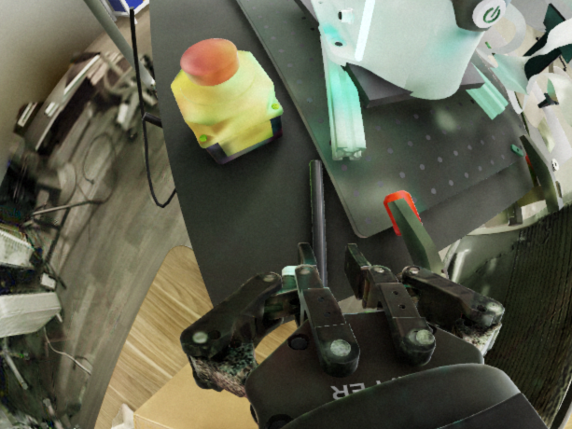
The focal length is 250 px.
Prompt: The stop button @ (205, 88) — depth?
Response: The camera is 17 cm from the stop button @ (205, 88).

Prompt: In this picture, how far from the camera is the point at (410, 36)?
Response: Maybe 15 cm.

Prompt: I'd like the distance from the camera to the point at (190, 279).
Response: That's 48 cm.

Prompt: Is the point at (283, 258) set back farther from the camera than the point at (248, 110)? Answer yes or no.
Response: Yes

